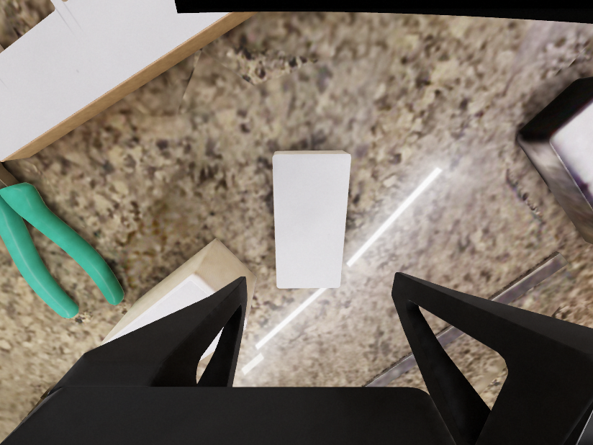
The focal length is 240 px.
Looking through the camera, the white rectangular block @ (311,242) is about 173 millimetres away.
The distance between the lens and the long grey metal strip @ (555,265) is 207 millimetres.
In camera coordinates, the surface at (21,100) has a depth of 131 millimetres.
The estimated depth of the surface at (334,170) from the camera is 154 millimetres.
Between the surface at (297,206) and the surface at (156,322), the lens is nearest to the surface at (156,322).
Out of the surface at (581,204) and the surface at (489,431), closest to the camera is the surface at (489,431).
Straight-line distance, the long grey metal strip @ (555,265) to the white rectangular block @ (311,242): 206 millimetres.
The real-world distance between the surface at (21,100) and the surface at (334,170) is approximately 187 millimetres.
